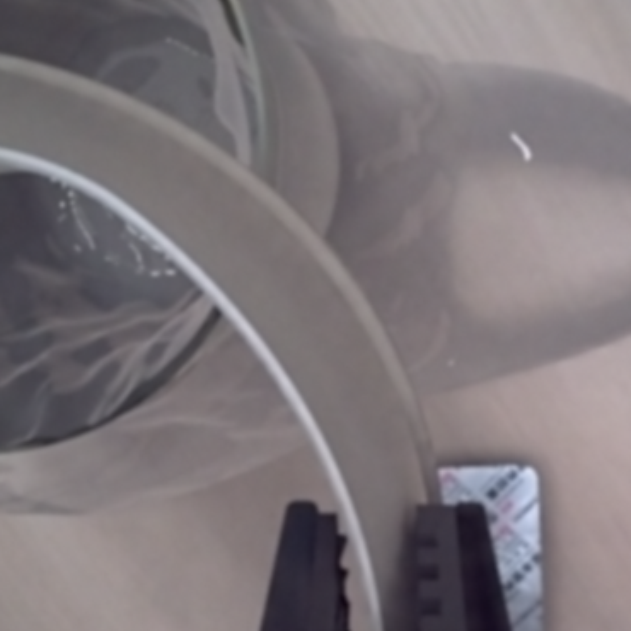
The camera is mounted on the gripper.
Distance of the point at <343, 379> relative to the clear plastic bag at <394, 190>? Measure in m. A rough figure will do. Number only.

0.14

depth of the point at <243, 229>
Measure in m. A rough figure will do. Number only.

0.09

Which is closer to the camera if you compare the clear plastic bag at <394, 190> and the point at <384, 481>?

point at <384, 481>

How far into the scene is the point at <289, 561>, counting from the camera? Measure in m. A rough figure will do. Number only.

0.08

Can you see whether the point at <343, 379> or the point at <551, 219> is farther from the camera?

point at <551, 219>

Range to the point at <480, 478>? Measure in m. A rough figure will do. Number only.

0.29

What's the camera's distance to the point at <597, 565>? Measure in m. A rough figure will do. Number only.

0.29

